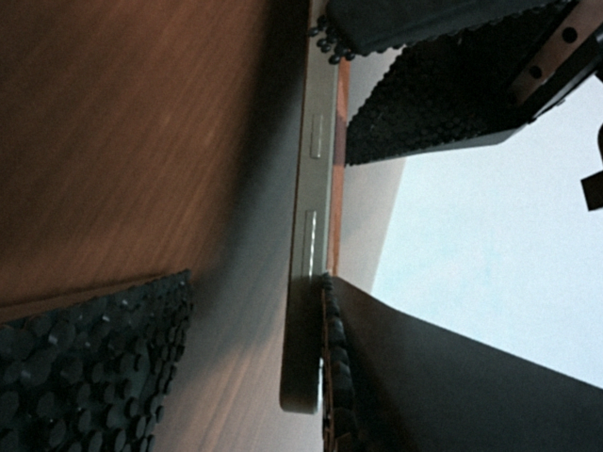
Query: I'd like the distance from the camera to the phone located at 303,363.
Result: Around 0.077 metres
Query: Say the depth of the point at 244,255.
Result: Around 0.139 metres
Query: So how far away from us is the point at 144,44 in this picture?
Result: Around 0.079 metres
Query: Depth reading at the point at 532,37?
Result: Around 0.123 metres
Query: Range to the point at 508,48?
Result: Around 0.136 metres
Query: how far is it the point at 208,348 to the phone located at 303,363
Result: Around 0.062 metres
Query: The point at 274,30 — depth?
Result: Around 0.127 metres
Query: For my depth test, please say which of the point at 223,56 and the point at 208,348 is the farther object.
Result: The point at 208,348
